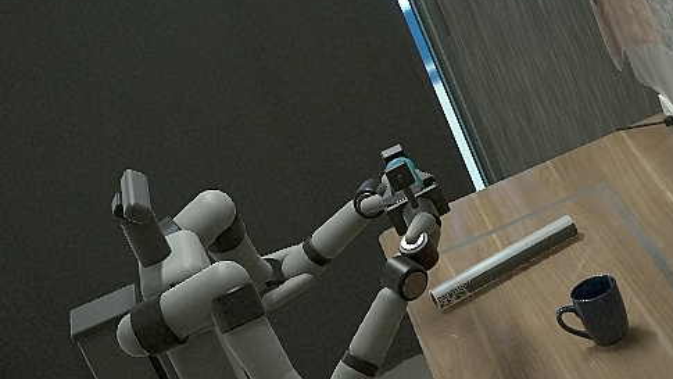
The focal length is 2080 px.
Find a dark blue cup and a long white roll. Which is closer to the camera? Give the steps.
Dark blue cup: at (600, 314), depth ≈ 360.0 cm
Long white roll: at (462, 282), depth ≈ 399.1 cm
Compare the depths: 360.0 < 399.1
Closer: dark blue cup
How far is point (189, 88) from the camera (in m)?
5.406
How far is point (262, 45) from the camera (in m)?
5.391
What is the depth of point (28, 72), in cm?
531.9
